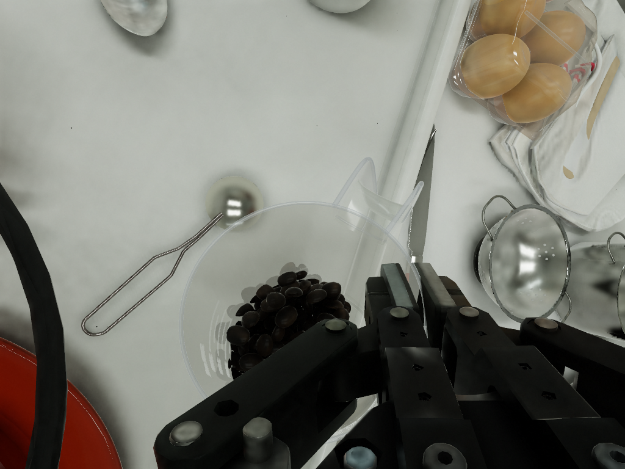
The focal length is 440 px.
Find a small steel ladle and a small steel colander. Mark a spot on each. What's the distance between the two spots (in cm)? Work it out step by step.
Small steel ladle: pixel (237, 200), depth ~ 29.9 cm
Small steel colander: pixel (536, 273), depth ~ 40.3 cm
Difference across the image ~ 26.0 cm
Depth difference = 40.3 - 29.9 = 10.4 cm
Total distance = sqrt(difference across the image**2 + depth difference**2) = sqrt(26.0**2 + 10.4**2) = 28.0 cm
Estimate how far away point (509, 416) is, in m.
0.088
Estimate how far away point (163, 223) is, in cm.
28.3
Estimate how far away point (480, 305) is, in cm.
39.9
